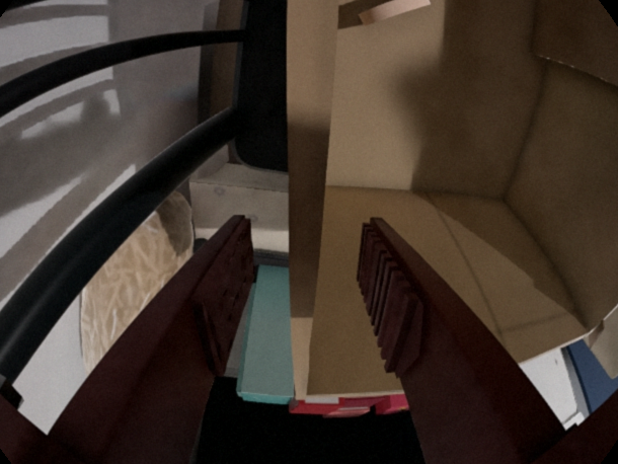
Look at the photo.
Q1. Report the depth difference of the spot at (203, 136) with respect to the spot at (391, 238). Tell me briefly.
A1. The spot at (203, 136) sits 14 cm further back.

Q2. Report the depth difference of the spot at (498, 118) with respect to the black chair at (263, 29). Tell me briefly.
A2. The spot at (498, 118) sits 4 cm further back.

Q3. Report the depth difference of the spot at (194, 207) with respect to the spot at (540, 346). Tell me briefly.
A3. The spot at (194, 207) sits 20 cm further back.

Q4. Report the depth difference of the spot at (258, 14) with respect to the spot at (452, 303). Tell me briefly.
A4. The spot at (258, 14) sits 14 cm further back.

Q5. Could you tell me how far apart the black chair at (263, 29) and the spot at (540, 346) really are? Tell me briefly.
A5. About 38 cm apart.

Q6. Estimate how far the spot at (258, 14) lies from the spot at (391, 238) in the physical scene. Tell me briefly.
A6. That's roughly 25 cm.

